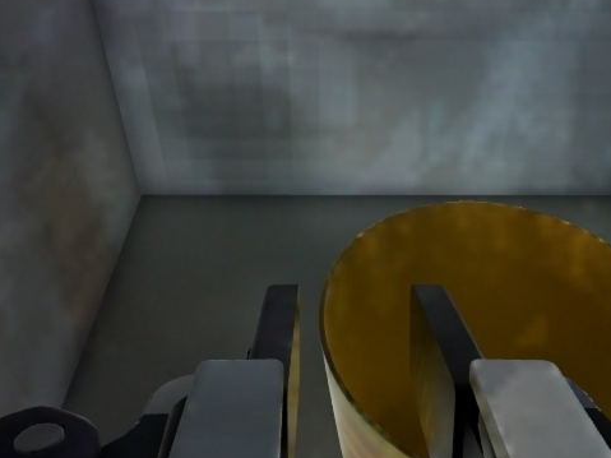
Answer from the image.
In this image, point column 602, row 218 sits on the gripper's right.
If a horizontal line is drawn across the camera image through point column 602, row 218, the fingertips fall below it.
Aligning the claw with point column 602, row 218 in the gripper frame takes 13 centimeters right and 3 centimeters down.
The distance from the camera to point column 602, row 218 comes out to 28 centimeters.
